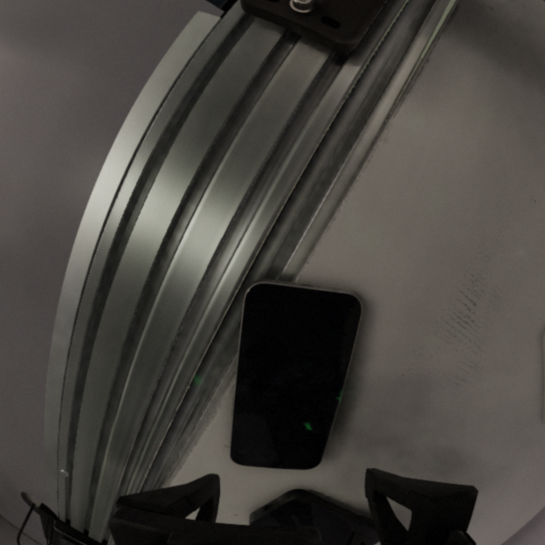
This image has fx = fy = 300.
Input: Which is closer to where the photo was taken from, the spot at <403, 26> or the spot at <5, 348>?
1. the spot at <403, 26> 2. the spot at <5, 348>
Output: 1
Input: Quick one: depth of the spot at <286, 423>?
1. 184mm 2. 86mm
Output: 1
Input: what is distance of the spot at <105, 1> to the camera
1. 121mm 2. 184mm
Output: 1
